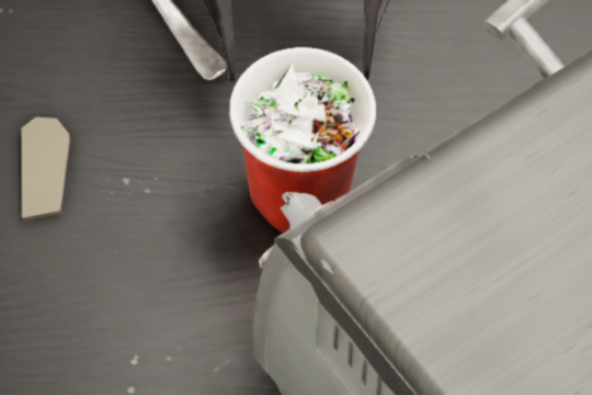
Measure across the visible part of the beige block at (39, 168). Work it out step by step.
True size ≈ 2.6 cm
Endpoints: (21, 168), (65, 168)
Apparent size = 65 - 21 = 44 px
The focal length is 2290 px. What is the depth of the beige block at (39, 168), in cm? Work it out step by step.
Depth = focal length * true size / apparent size = 2290 * 2.6 / 44 = 135.3 cm
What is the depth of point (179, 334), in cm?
127.5
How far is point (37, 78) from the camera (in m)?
1.360
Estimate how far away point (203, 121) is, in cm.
134.8
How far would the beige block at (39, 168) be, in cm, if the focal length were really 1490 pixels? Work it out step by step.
Depth = focal length * true size / apparent size = 1490 * 2.6 / 44 = 88.0 cm
